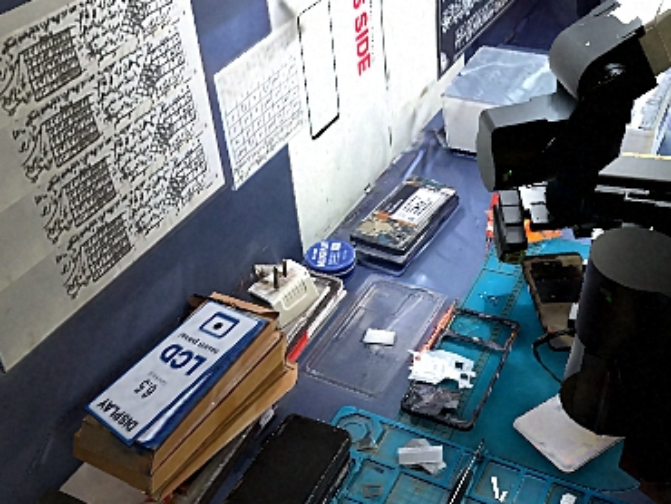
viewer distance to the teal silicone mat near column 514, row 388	81.0 cm
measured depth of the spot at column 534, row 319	88.5 cm
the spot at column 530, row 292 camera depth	91.5 cm
